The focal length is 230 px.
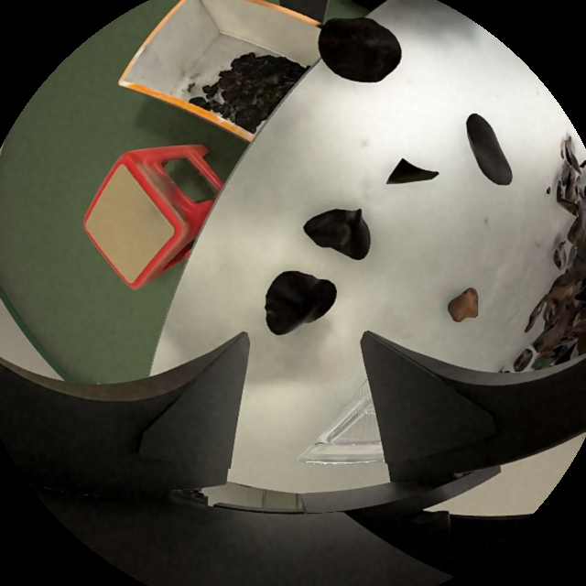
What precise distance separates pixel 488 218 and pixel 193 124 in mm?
989

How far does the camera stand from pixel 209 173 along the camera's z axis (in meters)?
0.63

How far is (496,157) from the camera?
0.08 meters

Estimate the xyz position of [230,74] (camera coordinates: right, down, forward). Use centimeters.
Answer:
(-23.3, -81.2, 53.1)

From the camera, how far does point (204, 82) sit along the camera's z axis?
55.6 cm

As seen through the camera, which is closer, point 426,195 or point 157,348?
point 426,195

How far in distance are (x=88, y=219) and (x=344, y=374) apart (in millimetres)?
683

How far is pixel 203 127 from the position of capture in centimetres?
67.4

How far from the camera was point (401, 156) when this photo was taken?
0.10 metres

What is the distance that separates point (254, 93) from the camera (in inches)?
22.04

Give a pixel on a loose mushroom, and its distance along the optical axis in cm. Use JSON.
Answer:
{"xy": [282, 297], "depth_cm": 13.2}

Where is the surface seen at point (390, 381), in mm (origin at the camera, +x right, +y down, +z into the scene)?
(40, 36, 82)

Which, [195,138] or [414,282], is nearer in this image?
[414,282]

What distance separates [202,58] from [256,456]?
4.126ft

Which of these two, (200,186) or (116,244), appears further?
(200,186)

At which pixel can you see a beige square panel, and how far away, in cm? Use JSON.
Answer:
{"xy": [124, 216], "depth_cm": 40.8}

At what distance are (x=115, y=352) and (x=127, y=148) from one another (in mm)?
1421

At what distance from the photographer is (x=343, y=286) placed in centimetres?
14.4

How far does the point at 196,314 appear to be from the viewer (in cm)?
15.6
